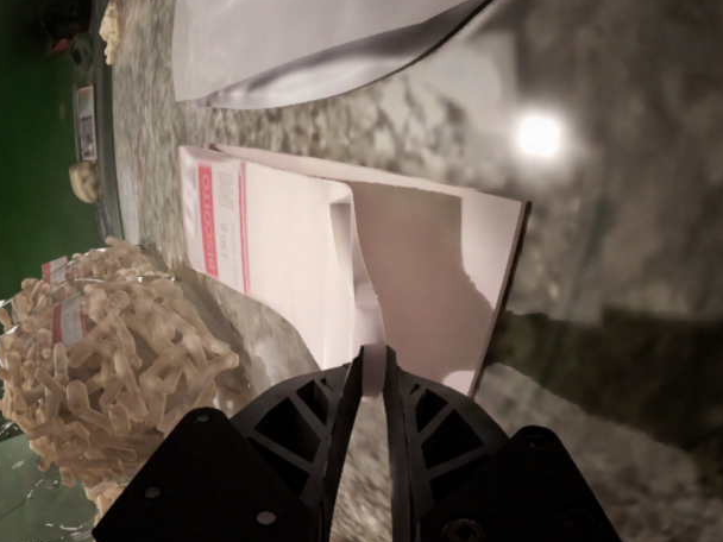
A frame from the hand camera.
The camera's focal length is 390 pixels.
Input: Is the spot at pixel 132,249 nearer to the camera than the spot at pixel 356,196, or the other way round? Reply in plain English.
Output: Depth-wise, of the spot at pixel 356,196 and the spot at pixel 132,249, the nearer is the spot at pixel 356,196.
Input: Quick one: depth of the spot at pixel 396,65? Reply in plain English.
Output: The distance from the camera to the spot at pixel 396,65 is 13.1 cm.
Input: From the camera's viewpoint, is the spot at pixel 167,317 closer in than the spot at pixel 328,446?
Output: no
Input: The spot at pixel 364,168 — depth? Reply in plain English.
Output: The range from the camera to the spot at pixel 364,168 is 15.7 cm.
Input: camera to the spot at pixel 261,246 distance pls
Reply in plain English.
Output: In this image, the depth of the spot at pixel 261,246 is roughly 22.6 cm.
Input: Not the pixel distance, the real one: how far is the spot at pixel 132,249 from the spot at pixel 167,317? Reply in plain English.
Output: A string stretched from the spot at pixel 132,249 to the spot at pixel 167,317 would measure 21.6 cm.
